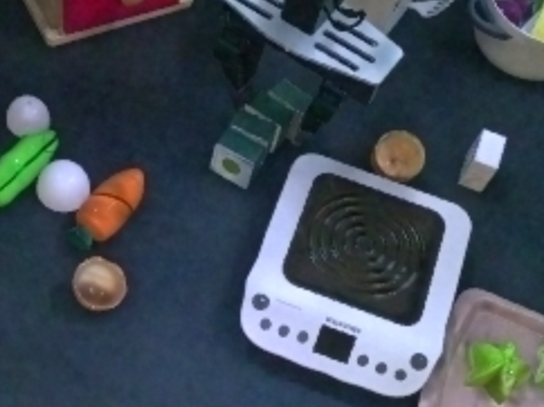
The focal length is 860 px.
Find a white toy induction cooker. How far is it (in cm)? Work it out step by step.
Pixel: (394, 284)
Edges: (262, 245), (449, 313)
Span in the image = √((449 − 262)² + (313 − 245)²) = 199 px
Physical span ≈ 15.2 cm
Distance = focal length × physical span ÷ span in the image = 860 × 15.2 ÷ 199 = 65.7 cm
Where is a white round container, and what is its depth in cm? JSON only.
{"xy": [529, 52], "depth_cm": 78.6}
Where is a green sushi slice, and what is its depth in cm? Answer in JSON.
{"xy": [279, 113], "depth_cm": 72.8}
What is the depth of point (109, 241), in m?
0.699
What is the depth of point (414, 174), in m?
0.738
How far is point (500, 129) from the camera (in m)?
0.795
